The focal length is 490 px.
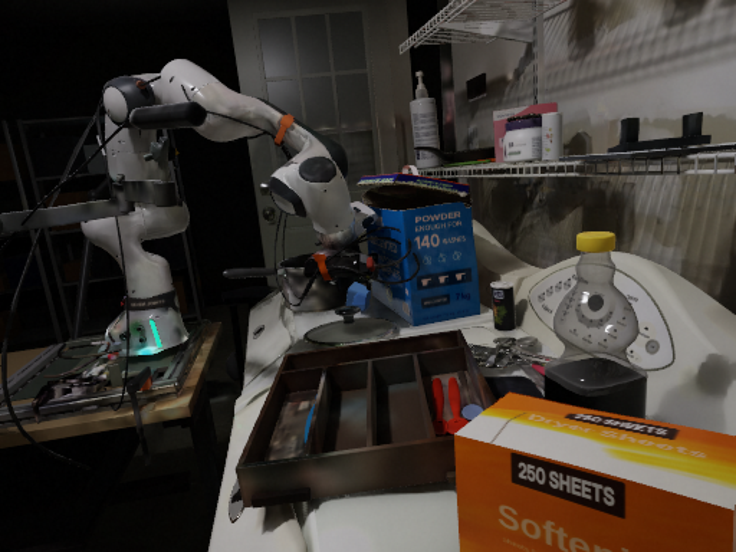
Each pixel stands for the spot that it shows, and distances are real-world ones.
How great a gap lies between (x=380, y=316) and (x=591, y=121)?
0.718 m

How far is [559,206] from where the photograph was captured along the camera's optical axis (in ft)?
4.594

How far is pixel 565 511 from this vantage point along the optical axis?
13.25 inches

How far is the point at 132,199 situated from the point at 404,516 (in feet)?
2.219

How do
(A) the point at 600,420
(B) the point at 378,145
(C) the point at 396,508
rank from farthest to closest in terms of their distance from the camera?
(B) the point at 378,145 → (C) the point at 396,508 → (A) the point at 600,420

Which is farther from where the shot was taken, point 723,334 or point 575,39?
point 575,39

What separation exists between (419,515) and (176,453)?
2155mm

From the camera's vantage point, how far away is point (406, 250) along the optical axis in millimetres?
1005

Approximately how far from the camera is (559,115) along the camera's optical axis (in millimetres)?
977

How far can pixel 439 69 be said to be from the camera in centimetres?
272.0

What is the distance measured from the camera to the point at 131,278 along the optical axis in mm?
1249

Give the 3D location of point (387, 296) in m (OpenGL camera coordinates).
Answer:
(0.047, -0.050, -1.184)

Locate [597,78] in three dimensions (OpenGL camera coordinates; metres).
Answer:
(0.552, 0.475, -1.188)

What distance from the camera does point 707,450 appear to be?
33.6cm

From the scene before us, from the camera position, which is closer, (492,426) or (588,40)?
(492,426)

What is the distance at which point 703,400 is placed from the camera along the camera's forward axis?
55.9cm

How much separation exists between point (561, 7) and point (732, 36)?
518mm
